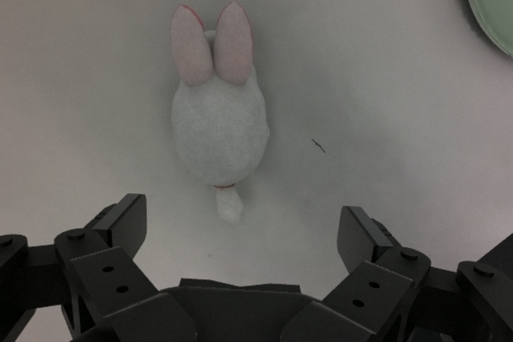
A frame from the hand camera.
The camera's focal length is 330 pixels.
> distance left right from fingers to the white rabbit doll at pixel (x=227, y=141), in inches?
left 0.5in
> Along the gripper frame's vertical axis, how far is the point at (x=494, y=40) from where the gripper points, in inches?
up 3.5in
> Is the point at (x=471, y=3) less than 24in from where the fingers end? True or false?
true
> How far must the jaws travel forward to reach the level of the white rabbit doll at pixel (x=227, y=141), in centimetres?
9.7cm
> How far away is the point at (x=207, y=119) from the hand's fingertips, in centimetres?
10.5cm
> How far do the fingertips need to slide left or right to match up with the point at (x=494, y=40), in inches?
right 8.1in
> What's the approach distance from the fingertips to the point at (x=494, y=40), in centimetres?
15.7cm
